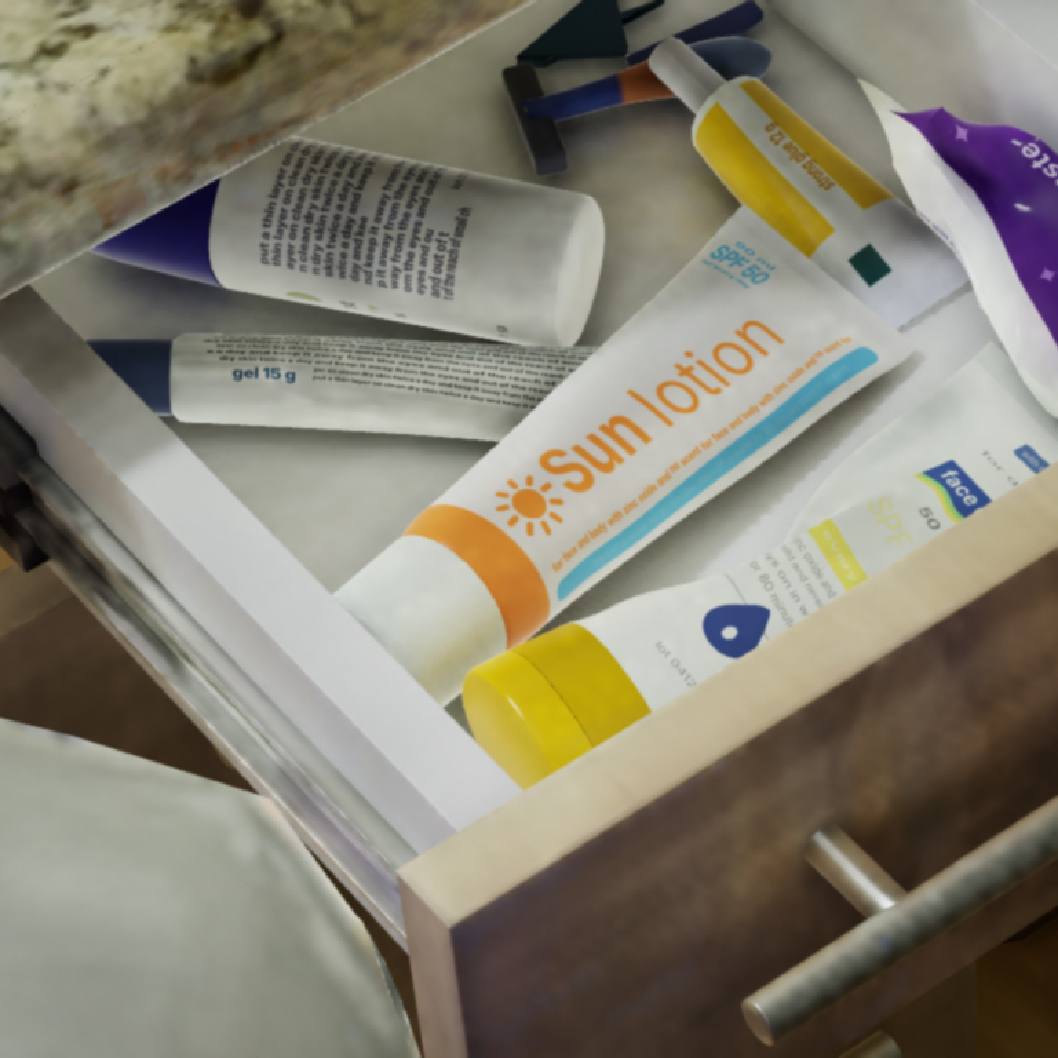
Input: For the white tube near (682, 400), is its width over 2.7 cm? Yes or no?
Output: Yes
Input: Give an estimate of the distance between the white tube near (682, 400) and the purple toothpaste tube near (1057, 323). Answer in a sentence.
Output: Between the white tube near (682, 400) and the purple toothpaste tube near (1057, 323), the distance is 8.6 cm.
